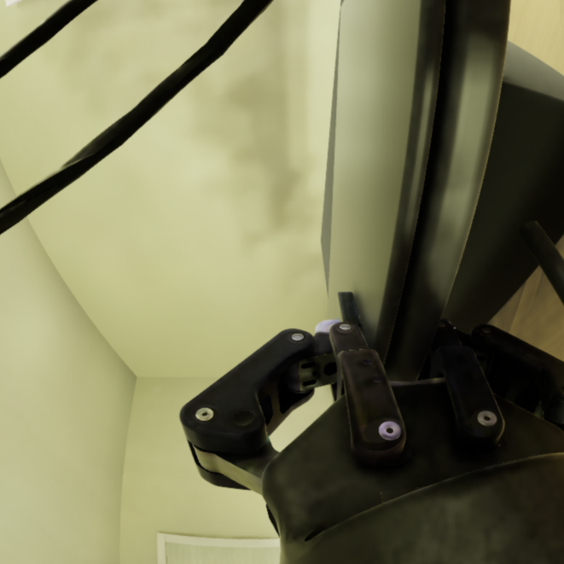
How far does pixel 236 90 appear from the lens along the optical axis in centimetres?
100.8

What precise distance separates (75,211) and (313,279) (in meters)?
1.28

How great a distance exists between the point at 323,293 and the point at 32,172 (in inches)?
65.13

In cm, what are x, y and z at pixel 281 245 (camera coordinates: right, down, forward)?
(-0.5, -17.4, 154.8)

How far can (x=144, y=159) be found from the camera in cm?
118.8

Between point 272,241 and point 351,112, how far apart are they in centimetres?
137.7

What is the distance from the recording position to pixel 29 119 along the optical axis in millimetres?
979

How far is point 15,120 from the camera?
3.181 feet

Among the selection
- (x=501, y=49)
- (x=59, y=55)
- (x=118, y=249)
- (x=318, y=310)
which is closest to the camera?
(x=501, y=49)

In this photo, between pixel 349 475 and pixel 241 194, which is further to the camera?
pixel 241 194

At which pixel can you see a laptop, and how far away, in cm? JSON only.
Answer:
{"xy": [417, 159], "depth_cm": 6.6}

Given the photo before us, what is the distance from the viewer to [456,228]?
75 mm

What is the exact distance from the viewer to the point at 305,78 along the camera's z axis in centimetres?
98.1

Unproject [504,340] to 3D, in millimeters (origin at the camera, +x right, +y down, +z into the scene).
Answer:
(82, 23, 100)

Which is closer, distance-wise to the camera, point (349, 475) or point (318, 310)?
point (349, 475)

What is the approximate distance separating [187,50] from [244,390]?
3.886 feet

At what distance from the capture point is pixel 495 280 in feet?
0.55

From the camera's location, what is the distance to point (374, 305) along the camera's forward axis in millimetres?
108
